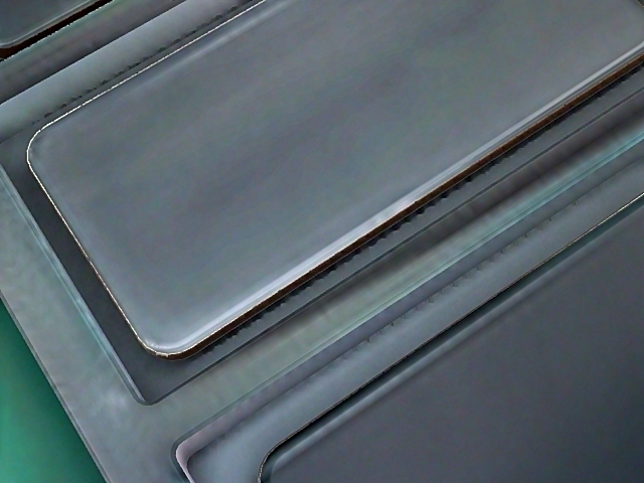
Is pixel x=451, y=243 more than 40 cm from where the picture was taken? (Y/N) N.
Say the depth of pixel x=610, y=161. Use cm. Approx. 24.0 cm.
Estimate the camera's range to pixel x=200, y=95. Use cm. Approx. 25.7 cm.
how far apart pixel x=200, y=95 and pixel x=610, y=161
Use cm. Approx. 10.5 cm.
